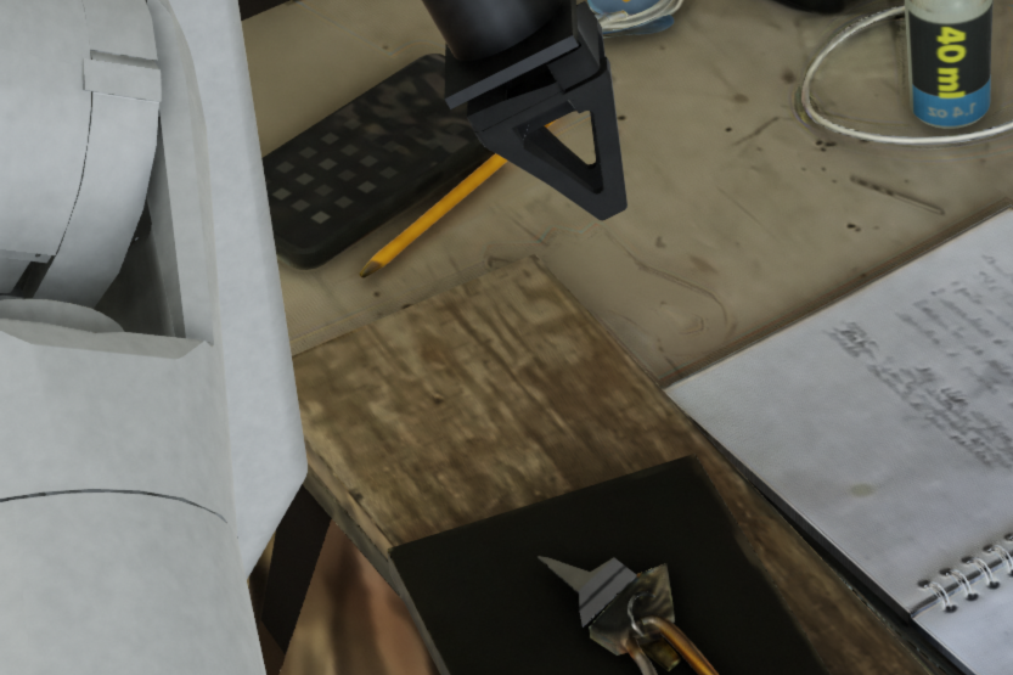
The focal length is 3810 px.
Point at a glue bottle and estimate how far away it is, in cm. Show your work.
Pixel: (963, 74)
Endpoints: (906, 31), (992, 31)
Size in the image = 992 - 906 = 86 px
Physical size ≈ 4.4 cm
Depth = focal length × physical size / size in the image = 3810 × 4.4 / 86 = 194.9 cm
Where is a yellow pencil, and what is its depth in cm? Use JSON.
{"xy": [477, 180], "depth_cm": 198.0}
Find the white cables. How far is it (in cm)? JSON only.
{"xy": [850, 133], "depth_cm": 197.2}
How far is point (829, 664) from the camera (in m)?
1.689
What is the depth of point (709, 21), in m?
2.083
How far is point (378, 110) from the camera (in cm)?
201.9
